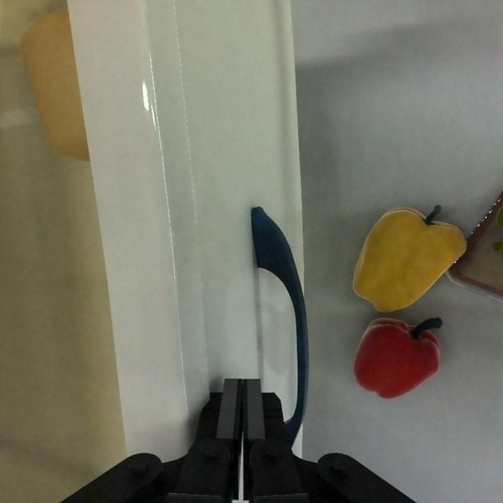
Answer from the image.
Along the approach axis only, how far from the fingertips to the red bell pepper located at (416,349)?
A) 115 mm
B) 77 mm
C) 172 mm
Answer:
C) 172 mm
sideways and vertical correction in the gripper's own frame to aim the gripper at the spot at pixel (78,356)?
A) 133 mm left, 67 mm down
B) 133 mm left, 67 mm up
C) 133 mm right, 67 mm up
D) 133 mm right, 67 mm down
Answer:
A) 133 mm left, 67 mm down
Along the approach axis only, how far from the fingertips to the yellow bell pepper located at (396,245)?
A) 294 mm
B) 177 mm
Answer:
B) 177 mm
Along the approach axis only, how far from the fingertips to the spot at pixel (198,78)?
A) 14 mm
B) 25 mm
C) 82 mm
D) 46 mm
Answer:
A) 14 mm
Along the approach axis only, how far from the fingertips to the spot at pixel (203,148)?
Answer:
12 mm
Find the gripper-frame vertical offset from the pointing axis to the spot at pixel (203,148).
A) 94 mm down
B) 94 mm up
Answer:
B) 94 mm up
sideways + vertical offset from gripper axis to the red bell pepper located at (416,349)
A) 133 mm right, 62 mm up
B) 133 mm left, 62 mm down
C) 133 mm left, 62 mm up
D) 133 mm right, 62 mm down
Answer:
D) 133 mm right, 62 mm down
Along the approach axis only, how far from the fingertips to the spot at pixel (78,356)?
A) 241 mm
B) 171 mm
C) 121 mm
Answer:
B) 171 mm
